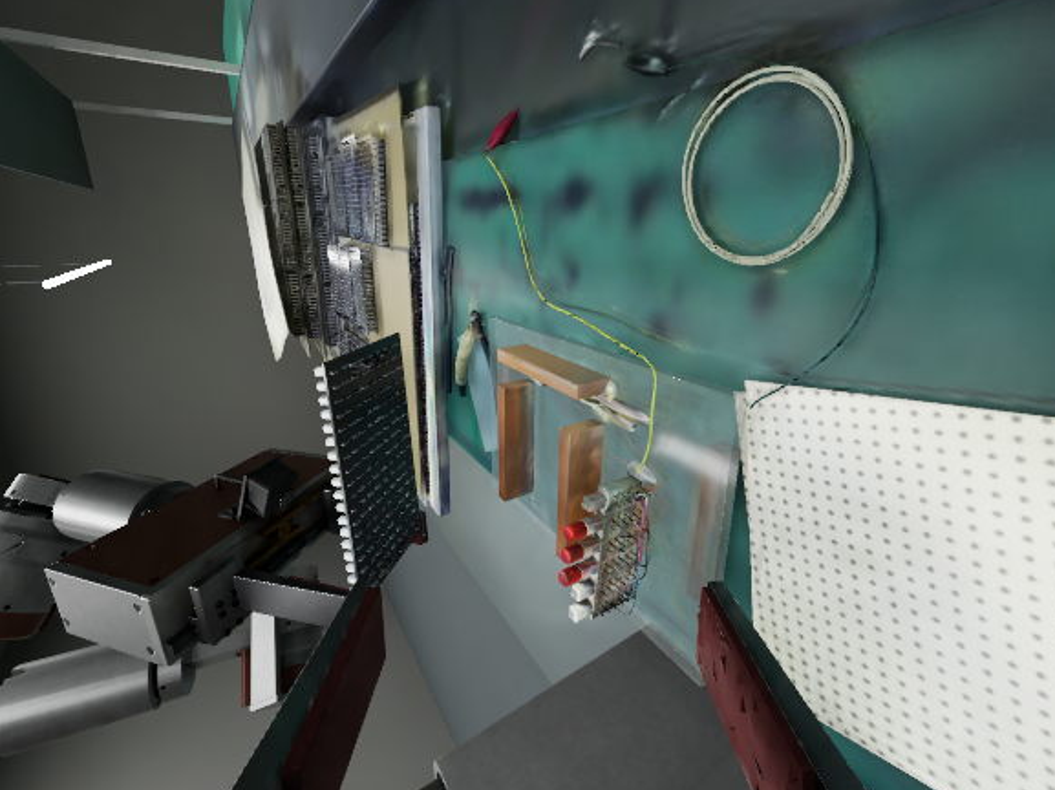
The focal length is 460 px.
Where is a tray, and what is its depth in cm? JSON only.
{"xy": [425, 189], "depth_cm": 53.5}
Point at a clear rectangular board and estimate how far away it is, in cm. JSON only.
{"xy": [640, 461], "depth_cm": 29.4}
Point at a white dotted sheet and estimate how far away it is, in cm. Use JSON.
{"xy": [893, 545], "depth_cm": 19.9}
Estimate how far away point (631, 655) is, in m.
0.496
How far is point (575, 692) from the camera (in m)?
0.457
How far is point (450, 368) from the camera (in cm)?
59.2
